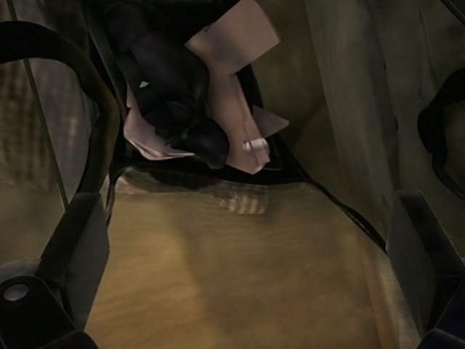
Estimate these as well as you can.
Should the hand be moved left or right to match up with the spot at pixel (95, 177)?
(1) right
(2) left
(2) left
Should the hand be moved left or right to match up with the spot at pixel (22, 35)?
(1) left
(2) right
(1) left
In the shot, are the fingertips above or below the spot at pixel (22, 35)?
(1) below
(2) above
(1) below
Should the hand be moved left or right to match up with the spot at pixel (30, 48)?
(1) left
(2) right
(1) left
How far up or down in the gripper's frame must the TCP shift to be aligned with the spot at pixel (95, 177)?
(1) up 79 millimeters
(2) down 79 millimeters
(2) down 79 millimeters
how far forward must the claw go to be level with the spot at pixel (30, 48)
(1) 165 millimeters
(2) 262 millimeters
(1) 165 millimeters
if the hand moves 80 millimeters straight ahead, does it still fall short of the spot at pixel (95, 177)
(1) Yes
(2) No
(1) Yes
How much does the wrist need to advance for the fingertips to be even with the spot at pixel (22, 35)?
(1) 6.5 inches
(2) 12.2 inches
(1) 6.5 inches
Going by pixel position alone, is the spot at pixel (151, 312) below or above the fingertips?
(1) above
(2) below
(2) below
